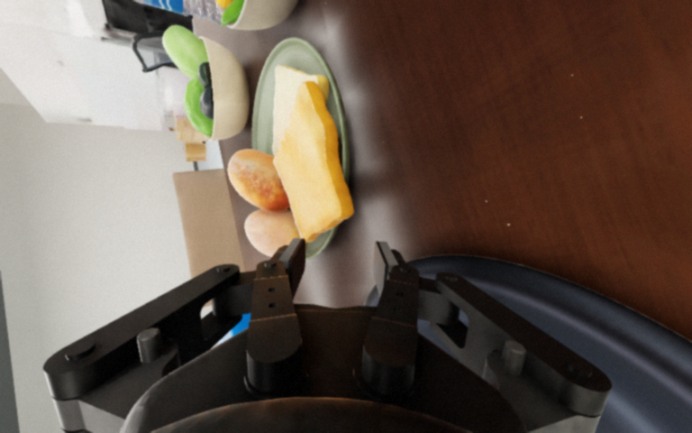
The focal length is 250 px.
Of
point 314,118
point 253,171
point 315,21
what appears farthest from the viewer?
point 253,171

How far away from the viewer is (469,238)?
0.508 feet

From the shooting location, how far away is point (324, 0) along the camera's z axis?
0.782 ft

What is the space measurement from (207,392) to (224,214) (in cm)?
105.6

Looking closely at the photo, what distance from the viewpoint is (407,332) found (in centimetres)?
6.1

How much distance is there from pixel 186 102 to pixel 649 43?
0.526 m

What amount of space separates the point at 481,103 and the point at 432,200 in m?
0.065

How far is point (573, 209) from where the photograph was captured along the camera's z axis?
0.114 metres

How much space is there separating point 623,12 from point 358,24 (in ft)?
0.557

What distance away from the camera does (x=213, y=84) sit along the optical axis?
383mm

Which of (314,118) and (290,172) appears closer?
(314,118)

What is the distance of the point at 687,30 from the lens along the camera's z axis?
0.276ft

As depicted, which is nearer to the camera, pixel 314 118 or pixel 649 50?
pixel 649 50

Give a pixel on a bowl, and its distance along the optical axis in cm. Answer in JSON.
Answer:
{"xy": [226, 70], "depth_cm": 39.5}

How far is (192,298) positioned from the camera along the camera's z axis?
0.276ft

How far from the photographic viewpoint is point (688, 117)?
8.6cm

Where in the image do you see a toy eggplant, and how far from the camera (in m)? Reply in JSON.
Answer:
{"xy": [207, 99], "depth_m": 0.387}

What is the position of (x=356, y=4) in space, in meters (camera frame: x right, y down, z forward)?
(0.009, -0.176, 0.206)

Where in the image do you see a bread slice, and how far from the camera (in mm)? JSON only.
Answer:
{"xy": [304, 172], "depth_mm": 248}

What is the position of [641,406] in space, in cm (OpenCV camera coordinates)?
(11.9, 7.6, 9.9)
